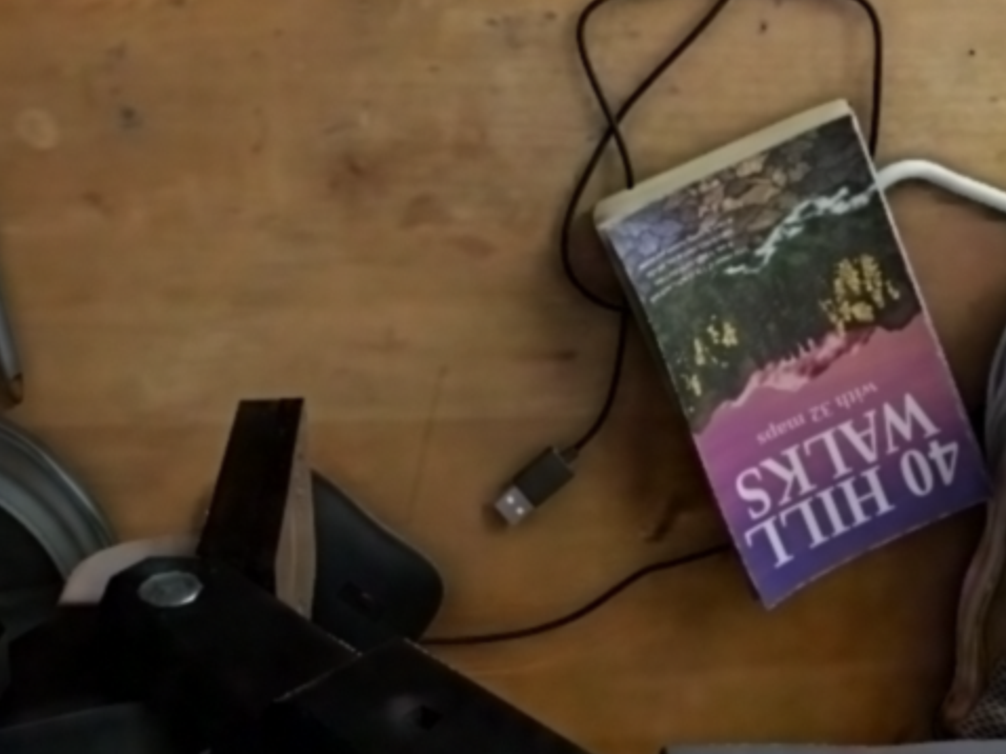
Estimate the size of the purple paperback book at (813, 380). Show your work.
Real size: about 17.2 cm
Opposite edges: (715, 147), (882, 543)
Size in the image = sqrt((882 - 715)^2 + (543 - 147)^2) = 430 px
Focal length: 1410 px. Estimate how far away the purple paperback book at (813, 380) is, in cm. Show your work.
Depth = focal length * real size / size in the image = 1410 * 17.2 / 430 = 56.4 cm
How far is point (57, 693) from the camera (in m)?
0.109
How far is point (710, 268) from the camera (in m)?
0.547
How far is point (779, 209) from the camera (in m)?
0.545
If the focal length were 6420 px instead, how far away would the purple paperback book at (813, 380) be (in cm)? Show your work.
Depth = focal length * real size / size in the image = 6420 * 17.2 / 430 = 256.8 cm
